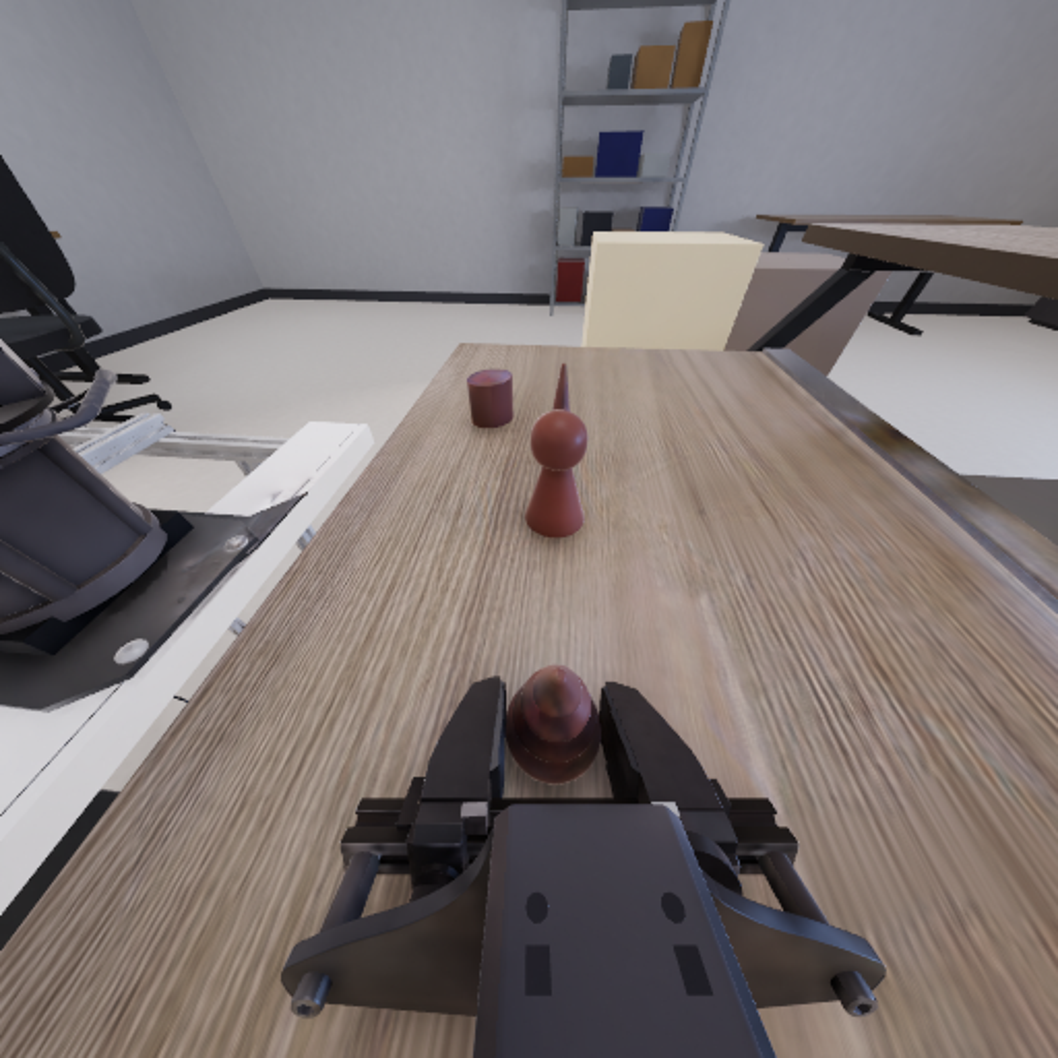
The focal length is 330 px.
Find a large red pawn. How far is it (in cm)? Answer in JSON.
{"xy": [556, 451], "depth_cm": 16.8}
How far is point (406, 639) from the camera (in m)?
0.16
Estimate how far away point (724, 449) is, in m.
0.28
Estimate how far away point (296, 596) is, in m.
0.18
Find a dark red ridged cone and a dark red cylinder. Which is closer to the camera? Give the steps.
Dark red ridged cone: pixel (563, 728), depth ≈ 9.4 cm
Dark red cylinder: pixel (494, 408), depth ≈ 29.1 cm
Comparison: 9.4 < 29.1
Closer: dark red ridged cone
